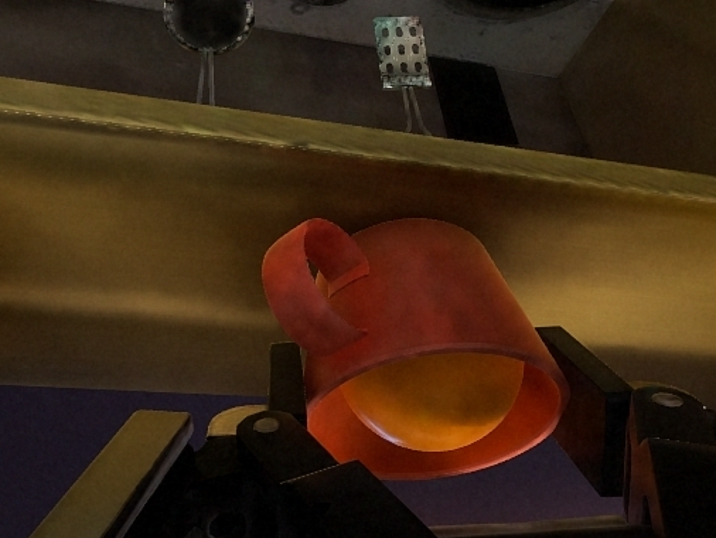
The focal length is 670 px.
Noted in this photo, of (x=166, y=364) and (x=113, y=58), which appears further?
(x=113, y=58)

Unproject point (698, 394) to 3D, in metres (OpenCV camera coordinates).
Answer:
(0.133, 0.048, 0.285)

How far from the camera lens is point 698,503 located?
9.0 centimetres

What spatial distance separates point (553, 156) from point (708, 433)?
7.0 cm

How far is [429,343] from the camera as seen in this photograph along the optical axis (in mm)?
129

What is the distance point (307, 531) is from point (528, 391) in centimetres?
8.6

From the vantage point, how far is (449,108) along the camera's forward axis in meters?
0.412

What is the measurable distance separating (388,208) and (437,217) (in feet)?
0.043

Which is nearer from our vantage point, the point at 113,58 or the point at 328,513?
the point at 328,513

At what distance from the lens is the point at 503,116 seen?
424mm

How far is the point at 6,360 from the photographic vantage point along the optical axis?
205 millimetres

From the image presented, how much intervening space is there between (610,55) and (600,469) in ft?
1.115

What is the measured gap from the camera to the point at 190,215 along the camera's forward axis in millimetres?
152

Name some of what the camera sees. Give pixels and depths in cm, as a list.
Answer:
- hanging spatula (394, 84): 32.0 cm

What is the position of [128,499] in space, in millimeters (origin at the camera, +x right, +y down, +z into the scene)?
(-31, 31, 91)

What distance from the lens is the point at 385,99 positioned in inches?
15.72

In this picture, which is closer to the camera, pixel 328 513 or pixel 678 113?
pixel 328 513

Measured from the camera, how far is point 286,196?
149 mm
